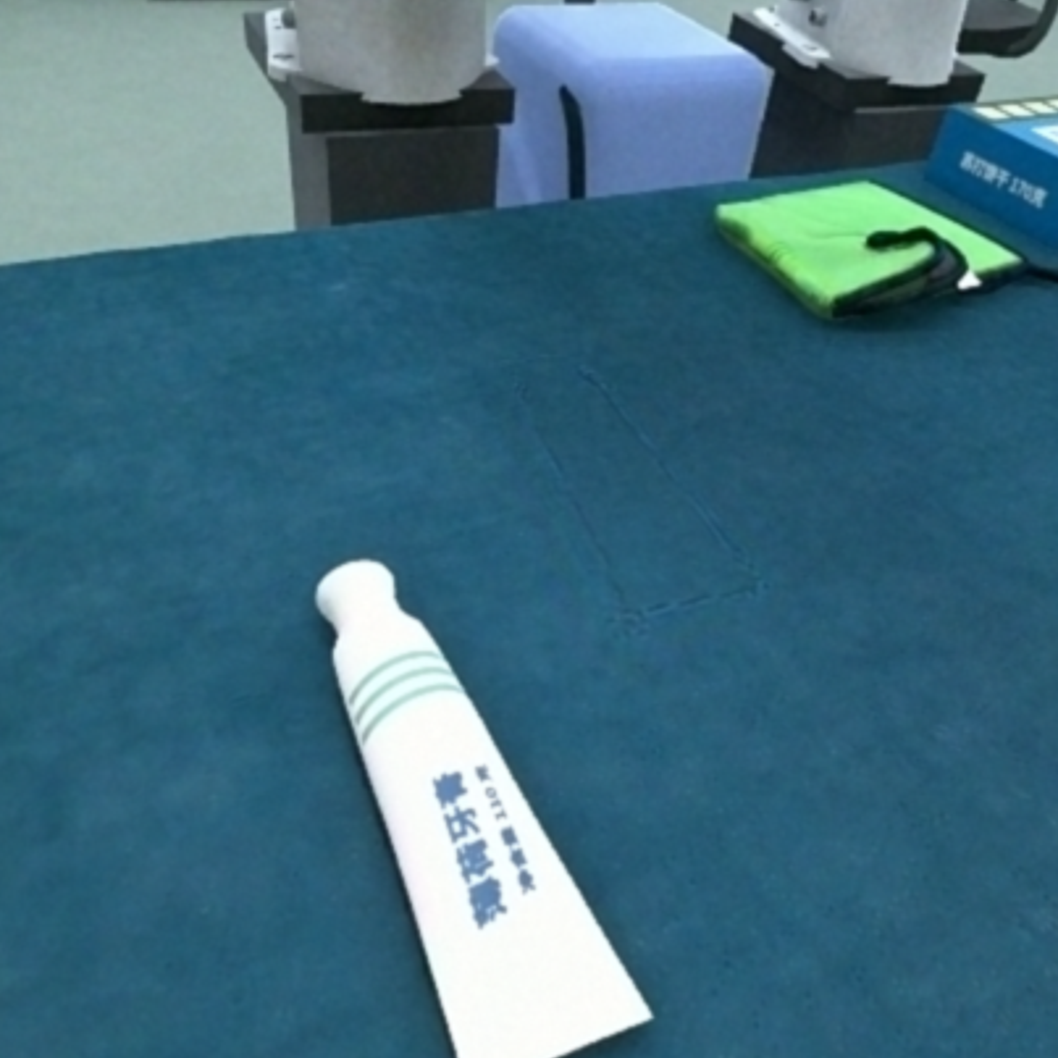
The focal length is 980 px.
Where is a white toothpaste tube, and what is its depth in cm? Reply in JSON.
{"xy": [497, 914], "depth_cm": 28.1}
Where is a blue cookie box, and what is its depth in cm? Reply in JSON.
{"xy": [1030, 169], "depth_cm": 72.0}
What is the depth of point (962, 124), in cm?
75.6
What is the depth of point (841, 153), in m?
0.945
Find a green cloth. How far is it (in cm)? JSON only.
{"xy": [875, 271], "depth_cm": 59.1}
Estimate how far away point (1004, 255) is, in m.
0.673
